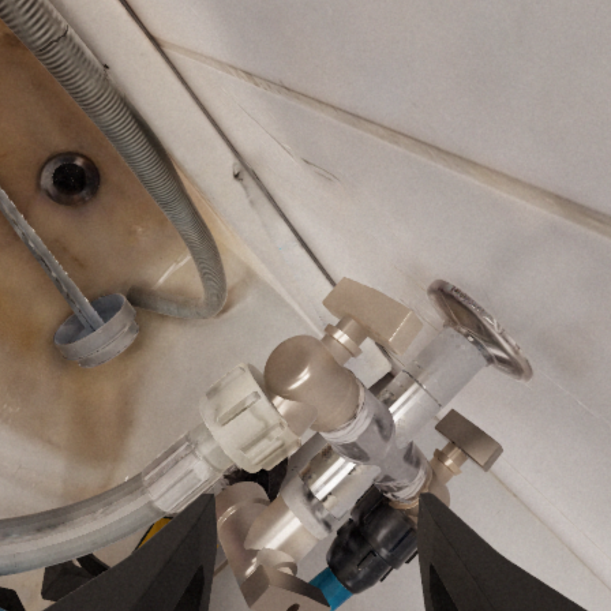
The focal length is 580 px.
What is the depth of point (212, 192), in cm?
43.6
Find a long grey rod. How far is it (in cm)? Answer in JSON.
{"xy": [107, 317], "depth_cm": 72.6}
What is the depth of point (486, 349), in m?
0.223
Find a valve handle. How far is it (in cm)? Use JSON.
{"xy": [362, 306], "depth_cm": 19.7}
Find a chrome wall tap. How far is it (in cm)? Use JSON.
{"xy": [326, 405], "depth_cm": 19.0}
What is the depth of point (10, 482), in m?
0.543
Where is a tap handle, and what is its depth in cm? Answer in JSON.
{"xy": [291, 606], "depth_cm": 20.2}
